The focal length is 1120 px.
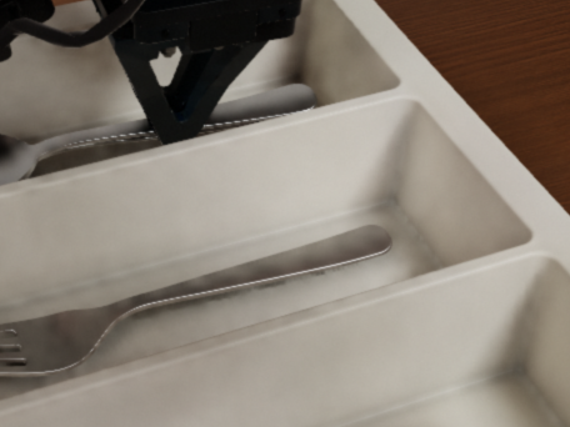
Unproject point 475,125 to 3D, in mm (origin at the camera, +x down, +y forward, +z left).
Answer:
(-36, 455, -77)

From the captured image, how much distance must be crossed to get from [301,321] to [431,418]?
6.8 cm

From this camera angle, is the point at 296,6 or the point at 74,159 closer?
the point at 296,6

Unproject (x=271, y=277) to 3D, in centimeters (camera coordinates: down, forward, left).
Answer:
(2.5, 44.4, 0.5)

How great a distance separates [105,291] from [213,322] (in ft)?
0.153

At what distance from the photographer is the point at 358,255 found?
18.04 inches

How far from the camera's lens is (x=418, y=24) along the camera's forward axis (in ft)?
1.975

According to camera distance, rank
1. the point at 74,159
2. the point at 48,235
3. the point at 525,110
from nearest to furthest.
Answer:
the point at 48,235, the point at 74,159, the point at 525,110

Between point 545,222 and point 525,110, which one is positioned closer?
point 545,222

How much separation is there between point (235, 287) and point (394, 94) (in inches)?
4.20

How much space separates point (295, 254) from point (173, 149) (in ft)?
0.215

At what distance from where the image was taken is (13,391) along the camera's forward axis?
408mm

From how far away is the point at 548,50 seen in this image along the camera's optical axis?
586 millimetres

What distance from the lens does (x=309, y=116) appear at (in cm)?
45.7

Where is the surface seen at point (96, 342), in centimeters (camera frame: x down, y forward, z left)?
(4.9, 41.9, 7.1)

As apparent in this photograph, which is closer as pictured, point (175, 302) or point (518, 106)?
point (175, 302)

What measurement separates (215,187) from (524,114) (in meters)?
0.173

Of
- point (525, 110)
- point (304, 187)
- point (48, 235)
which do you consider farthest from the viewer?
point (525, 110)

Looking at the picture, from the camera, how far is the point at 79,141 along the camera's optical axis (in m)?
0.470

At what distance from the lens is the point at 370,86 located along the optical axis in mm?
500

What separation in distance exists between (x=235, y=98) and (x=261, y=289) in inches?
5.11

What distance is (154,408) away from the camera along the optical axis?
1.200 ft

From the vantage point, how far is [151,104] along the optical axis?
45.6cm
